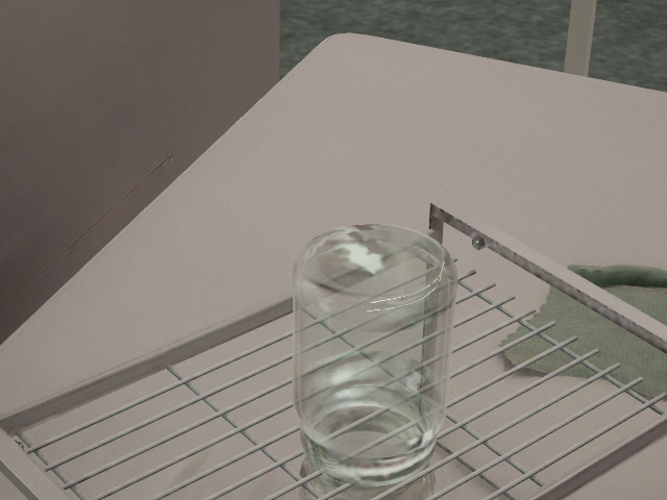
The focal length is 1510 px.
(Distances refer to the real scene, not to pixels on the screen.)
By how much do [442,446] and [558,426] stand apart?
22.2 centimetres

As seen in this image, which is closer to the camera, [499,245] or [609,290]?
[499,245]

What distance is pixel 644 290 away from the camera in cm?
115.3

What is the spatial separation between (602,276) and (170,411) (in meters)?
0.48

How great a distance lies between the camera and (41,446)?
0.77 metres

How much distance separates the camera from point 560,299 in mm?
1153

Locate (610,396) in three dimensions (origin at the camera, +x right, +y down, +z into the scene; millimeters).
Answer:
(149, 79, 810)

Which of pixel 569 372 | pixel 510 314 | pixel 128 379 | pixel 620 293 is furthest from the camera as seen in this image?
pixel 620 293

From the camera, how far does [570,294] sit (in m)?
0.86

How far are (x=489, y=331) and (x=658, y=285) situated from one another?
350mm

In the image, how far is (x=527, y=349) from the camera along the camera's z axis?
1.10m

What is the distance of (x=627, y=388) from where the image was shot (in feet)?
2.68

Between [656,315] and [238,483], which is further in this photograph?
[656,315]

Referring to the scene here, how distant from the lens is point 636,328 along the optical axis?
0.83 metres

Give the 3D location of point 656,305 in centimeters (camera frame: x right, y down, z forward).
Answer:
(24.2, 4.2, 113.2)

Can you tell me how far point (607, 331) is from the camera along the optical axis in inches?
43.97

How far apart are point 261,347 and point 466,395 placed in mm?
119
